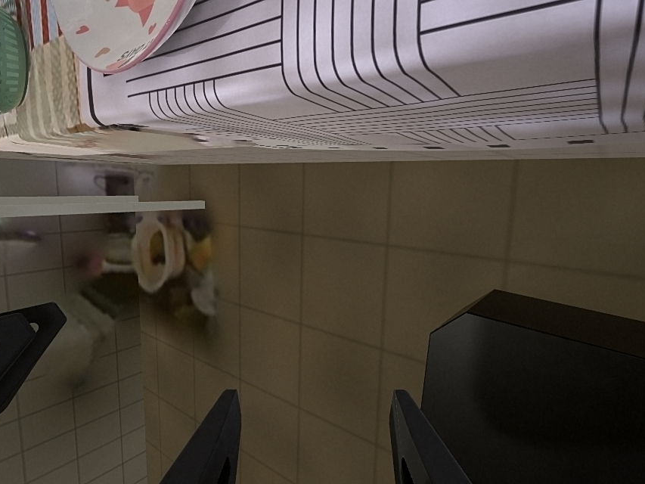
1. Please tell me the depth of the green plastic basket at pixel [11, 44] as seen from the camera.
375 mm or so.
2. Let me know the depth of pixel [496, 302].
About 778 mm.
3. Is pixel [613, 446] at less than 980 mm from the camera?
yes
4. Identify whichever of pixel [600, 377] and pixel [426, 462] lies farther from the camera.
Pixel [600, 377] is more distant.
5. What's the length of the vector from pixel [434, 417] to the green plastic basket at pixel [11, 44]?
Just about 854 mm.
